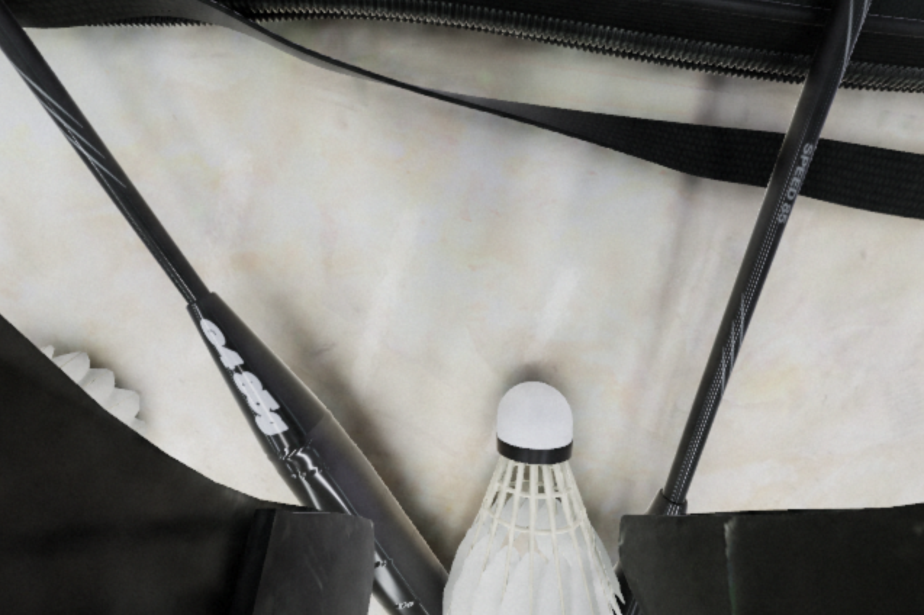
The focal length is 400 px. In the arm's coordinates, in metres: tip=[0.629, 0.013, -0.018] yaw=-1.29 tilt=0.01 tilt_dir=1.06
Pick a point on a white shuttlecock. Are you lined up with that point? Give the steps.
White shuttlecock: pixel (504, 596)
Spot straight below the gripper: (476, 383)
Offset right in the image ≈ 0.006 m
Offset up in the image ≈ -0.053 m
Image right, in the arm's axes = (cos(yaw), sin(yaw)) = (cos(-1.29), sin(-1.29)) = (0.277, -0.961)
Image up, in the arm's axes = (-sin(yaw), cos(yaw)) = (0.961, 0.277)
Move = offset right × image right + offset up × image up = 0.006 × (0.277, -0.961) + (-0.053) × (0.961, 0.277) = (-0.049, -0.020) m
Goal = tip + move = (0.629, 0.013) + (-0.049, -0.020) = (0.580, -0.007) m
Length of the move = √((-0.049)² + (-0.020)²) = 0.053 m
Lined up (within 0.02 m)? 0.053 ≥ 0.02, so no
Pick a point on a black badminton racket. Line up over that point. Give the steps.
Black badminton racket: pixel (403, 556)
Spot straight below the gripper: (476, 383)
Offset right in the image ≈ -0.027 m
Offset up in the image ≈ -0.054 m
Image right, in the arm's axes = (cos(yaw), sin(yaw)) = (cos(-1.29), sin(-1.29)) = (0.277, -0.961)
Image up, in the arm's axes = (-sin(yaw), cos(yaw)) = (0.961, 0.277)
Move = offset right × image right + offset up × image up = -0.027 × (0.277, -0.961) + (-0.054) × (0.961, 0.277) = (-0.059, 0.011) m
Goal = tip + move = (0.629, 0.013) + (-0.059, 0.011) = (0.570, 0.024) m
Length of the move = √((-0.059)² + 0.011²) = 0.060 m
Lined up already (within 0.02 m)? 0.060 ≥ 0.02, so no
